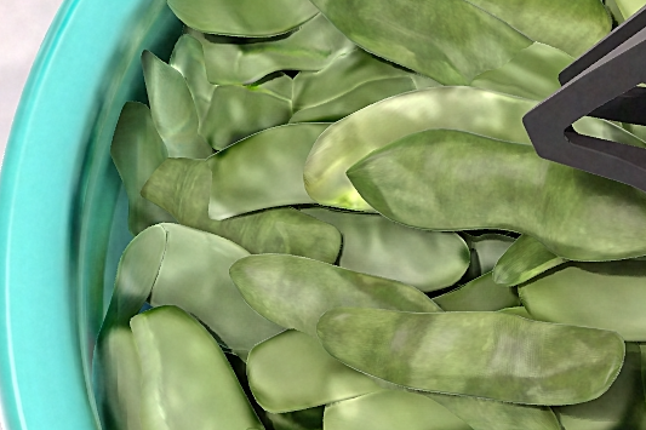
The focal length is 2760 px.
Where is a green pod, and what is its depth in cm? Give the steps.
Position in the image: (430, 350)
Edge pixels: (316, 331), (619, 372)
Apparent span = √((619 − 316)² + (372 − 331)²) = 306 px
Physical span ≈ 9.8 cm
Depth = focal length × physical span ÷ apparent span = 2760 × 9.8 ÷ 306 = 88.4 cm
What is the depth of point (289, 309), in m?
0.892
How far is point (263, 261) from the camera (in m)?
0.896
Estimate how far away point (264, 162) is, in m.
0.914
